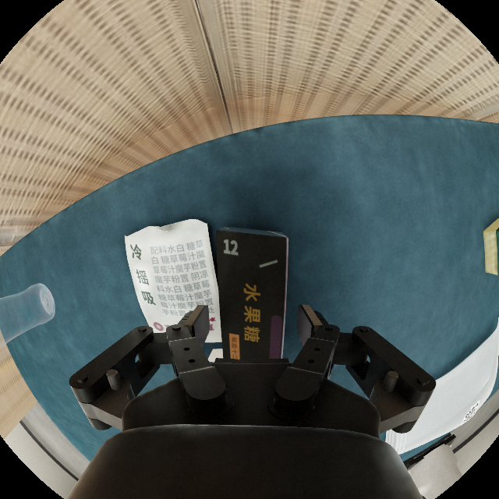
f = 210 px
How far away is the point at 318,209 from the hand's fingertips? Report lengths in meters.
0.108

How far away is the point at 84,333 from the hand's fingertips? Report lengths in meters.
0.234

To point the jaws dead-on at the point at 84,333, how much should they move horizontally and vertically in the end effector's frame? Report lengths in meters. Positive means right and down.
-0.220, 0.066

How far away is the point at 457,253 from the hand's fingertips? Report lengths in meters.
0.265

